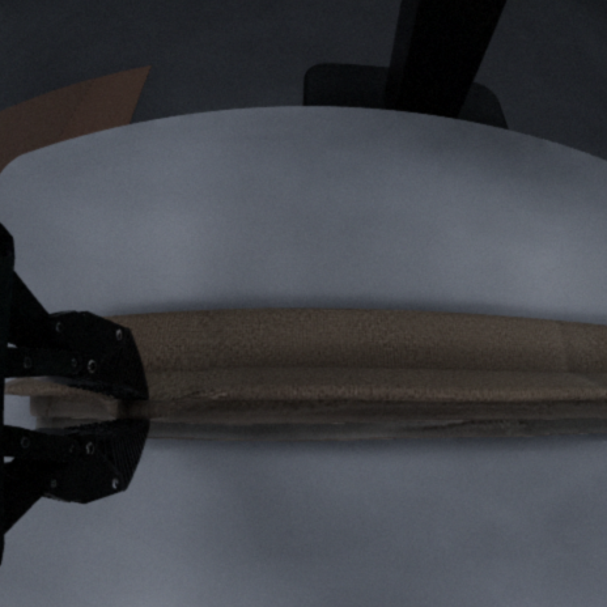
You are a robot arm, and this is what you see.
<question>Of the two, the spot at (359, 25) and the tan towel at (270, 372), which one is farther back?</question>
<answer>the spot at (359, 25)</answer>
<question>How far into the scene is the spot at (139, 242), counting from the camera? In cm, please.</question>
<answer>28.8 cm</answer>
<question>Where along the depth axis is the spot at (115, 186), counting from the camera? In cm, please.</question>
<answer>30.8 cm</answer>
